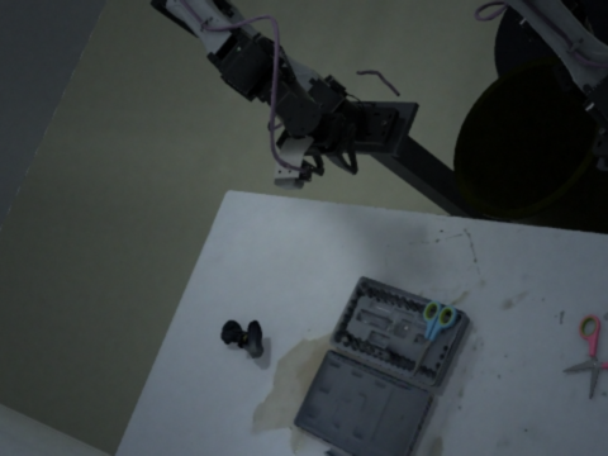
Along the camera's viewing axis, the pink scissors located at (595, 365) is 1.5 m out.
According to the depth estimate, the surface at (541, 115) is 2.0 m from the camera.
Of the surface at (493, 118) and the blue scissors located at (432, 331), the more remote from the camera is the surface at (493, 118).
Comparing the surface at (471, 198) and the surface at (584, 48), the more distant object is the surface at (471, 198).
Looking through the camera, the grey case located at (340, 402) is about 1.8 m away.
